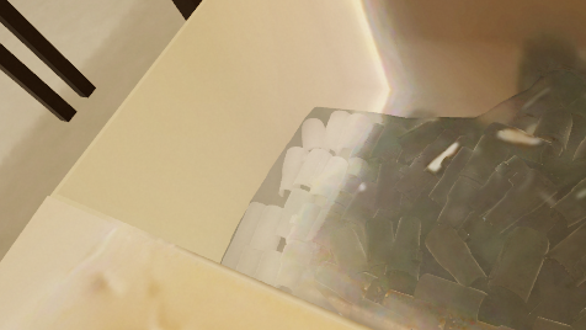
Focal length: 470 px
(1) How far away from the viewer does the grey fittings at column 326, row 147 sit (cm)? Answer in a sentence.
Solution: Relative to the camera, the grey fittings at column 326, row 147 sit at a depth of 42.8 cm.
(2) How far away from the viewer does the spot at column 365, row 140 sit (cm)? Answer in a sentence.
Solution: Relative to the camera, the spot at column 365, row 140 sits at a depth of 41.0 cm.
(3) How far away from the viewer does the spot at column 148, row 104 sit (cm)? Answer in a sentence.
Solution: Relative to the camera, the spot at column 148, row 104 sits at a depth of 31.2 cm.
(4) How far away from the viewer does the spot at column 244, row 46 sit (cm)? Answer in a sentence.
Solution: Relative to the camera, the spot at column 244, row 46 sits at a depth of 37.7 cm.
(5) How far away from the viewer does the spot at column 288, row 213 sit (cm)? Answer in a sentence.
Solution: Relative to the camera, the spot at column 288, row 213 sits at a depth of 39.0 cm.
